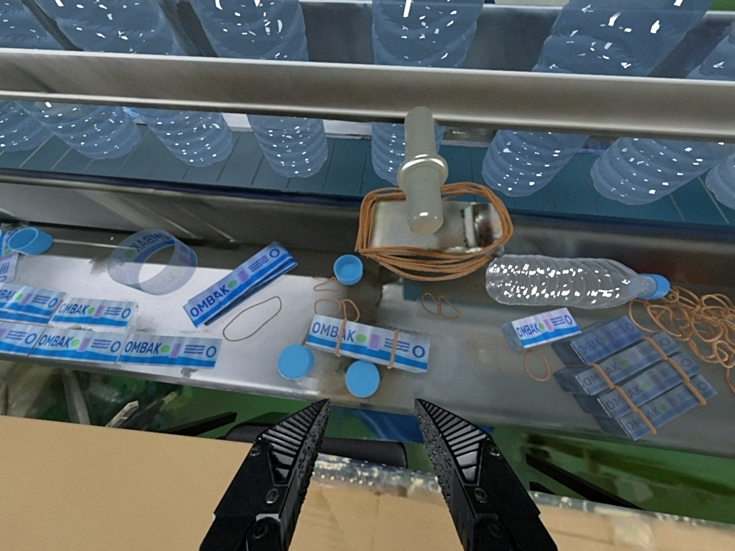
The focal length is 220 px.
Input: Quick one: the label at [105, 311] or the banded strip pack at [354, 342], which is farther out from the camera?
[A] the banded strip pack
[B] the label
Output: B
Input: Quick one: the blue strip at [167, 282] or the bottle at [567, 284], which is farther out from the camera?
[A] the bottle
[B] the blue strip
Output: B
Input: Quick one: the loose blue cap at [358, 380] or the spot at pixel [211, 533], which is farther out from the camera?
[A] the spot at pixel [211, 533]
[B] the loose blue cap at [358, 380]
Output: B
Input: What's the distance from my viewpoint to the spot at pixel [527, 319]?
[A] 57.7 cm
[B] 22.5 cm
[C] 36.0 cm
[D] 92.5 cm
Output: B
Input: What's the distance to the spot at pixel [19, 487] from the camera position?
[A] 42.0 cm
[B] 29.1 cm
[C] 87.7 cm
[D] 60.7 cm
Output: B
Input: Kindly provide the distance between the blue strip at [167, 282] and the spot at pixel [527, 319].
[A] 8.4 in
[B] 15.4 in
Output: B
